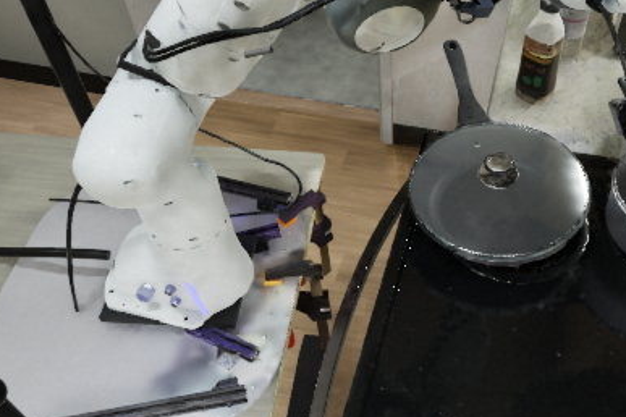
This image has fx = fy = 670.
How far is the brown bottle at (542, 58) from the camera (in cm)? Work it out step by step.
Physical size ≈ 7.2 cm
Opposite edges: (520, 54), (559, 61)
Size in pixels = √((559 - 520)² + (61 - 54)²) = 40 px
Distance = focal length · physical size / size in pixels = 670 · 7.2 / 40 = 120.6 cm
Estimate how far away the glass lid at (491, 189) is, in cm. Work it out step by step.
Physical size ≈ 26.4 cm
Opposite edges: (408, 189), (588, 189)
Size in pixels = 588 - 408 = 180 px
Distance = focal length · physical size / size in pixels = 670 · 26.4 / 180 = 98.3 cm
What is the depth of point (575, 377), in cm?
87.3
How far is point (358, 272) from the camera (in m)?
1.05
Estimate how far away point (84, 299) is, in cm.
104.7
